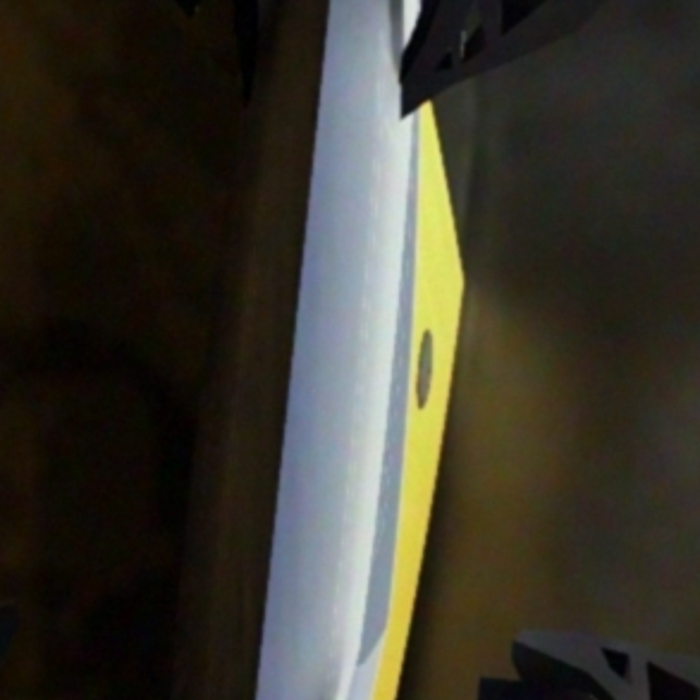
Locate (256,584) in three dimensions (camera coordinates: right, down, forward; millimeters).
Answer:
(-8, 21, 69)

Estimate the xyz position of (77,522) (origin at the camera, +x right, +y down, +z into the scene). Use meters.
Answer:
(-0.056, 0.036, 0.154)

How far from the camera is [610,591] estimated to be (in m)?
0.558

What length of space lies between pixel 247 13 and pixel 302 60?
0.048 meters

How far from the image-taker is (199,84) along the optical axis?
0.633 ft

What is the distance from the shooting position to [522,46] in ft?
0.373

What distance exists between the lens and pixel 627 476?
1.950 ft

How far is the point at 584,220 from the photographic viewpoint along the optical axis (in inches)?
28.34

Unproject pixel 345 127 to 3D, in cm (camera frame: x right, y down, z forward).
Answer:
(0.0, -2.2, 7.6)

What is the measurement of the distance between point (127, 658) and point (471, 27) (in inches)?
29.47

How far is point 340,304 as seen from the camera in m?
0.075

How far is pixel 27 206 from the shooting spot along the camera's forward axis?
0.132 meters

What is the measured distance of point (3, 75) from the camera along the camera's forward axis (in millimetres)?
121

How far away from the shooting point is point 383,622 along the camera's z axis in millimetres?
221
